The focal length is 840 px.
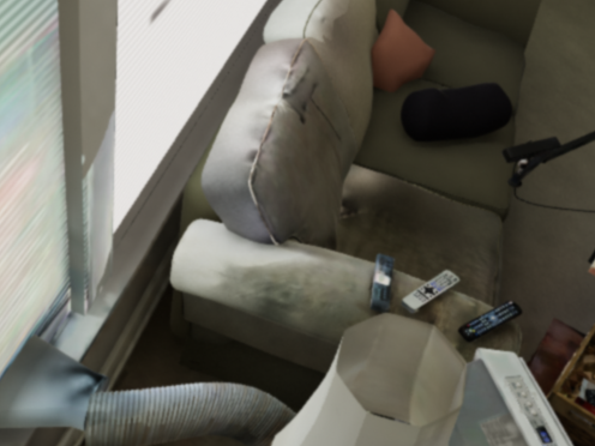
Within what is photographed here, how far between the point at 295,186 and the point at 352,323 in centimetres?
40.6

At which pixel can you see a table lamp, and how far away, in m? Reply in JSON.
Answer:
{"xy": [389, 350], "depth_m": 1.345}

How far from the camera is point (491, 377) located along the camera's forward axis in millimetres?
1884

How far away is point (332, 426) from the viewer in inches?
48.52

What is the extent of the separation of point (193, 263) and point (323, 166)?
53.8cm

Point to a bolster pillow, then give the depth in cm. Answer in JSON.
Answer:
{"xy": [487, 106], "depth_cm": 302.6}

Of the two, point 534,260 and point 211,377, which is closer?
point 211,377

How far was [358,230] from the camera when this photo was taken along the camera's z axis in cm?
268.0

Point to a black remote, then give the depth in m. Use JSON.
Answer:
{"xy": [508, 308], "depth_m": 2.161}

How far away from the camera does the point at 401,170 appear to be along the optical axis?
2933 millimetres

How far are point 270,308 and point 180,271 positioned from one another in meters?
0.25

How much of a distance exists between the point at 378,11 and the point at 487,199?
0.86 metres

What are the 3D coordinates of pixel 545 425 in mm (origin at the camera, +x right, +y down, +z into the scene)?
(542, 443, 1816)

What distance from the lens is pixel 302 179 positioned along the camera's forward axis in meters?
2.32

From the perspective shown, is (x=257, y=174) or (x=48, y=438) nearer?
(x=257, y=174)

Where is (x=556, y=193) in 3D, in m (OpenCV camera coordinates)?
(1.143, -0.130, 3.682)

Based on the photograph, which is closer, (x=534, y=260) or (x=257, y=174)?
(x=257, y=174)

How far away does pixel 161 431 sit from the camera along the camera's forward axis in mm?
1829

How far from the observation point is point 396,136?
3027 mm

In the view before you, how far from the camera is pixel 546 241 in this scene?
3.46 meters
